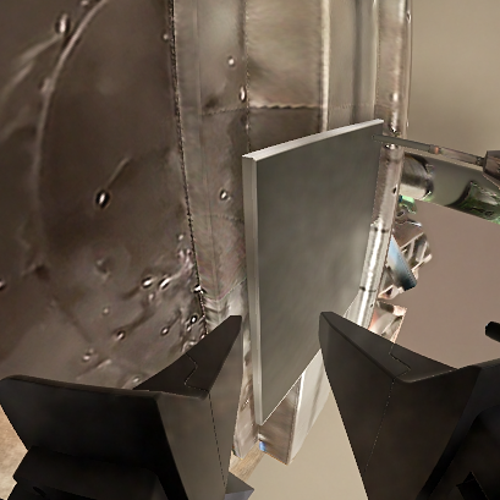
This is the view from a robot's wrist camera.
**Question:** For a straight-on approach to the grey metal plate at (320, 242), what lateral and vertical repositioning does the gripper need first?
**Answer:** 0.018 m right, then 0.025 m up

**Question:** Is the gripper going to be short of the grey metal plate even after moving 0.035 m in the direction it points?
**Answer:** nope

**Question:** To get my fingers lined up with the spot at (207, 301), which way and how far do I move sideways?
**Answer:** 0.033 m left

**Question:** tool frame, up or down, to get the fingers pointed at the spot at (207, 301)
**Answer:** down

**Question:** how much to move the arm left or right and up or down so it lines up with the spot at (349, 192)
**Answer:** 0.034 m right, then 0.044 m up

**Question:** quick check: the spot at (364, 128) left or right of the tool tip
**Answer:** right

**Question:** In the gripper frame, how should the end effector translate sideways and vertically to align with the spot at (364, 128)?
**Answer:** 0.043 m right, then 0.074 m up

